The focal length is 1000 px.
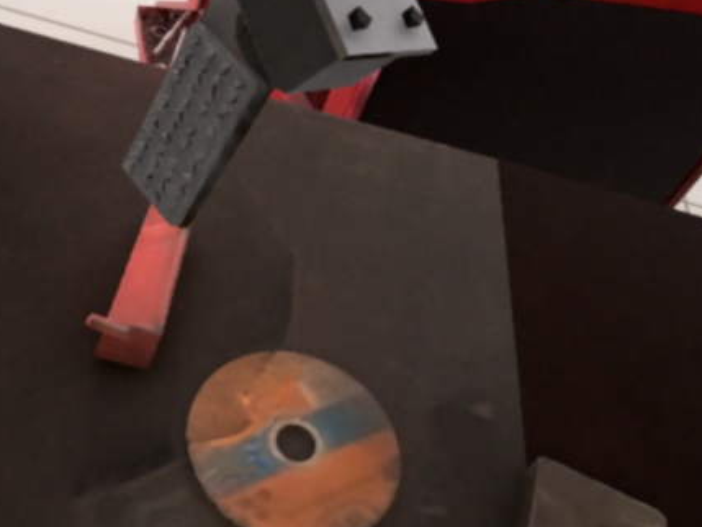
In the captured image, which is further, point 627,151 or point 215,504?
point 627,151

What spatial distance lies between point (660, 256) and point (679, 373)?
83mm

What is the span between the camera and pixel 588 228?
57.1 centimetres

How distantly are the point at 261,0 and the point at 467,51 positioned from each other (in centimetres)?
67.6

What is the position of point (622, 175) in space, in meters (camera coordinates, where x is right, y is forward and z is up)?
(0.268, 1.006, 0.087)

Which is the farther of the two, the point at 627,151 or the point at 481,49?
the point at 627,151

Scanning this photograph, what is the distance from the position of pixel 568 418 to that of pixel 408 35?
1.098 feet

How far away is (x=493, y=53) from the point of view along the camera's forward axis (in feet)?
2.725

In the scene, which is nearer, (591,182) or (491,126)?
(491,126)

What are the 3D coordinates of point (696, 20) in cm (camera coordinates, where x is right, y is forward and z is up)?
(29.0, 85.8, 20.5)

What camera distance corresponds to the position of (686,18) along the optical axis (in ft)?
2.800

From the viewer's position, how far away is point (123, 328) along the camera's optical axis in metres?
0.393

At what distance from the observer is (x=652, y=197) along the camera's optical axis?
3.433ft

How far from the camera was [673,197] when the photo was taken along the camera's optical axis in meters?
1.057

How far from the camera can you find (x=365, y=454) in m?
0.421

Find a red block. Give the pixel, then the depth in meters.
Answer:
(130,310), 0.401 meters

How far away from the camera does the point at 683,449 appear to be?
486 mm

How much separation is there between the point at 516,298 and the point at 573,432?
0.078 meters
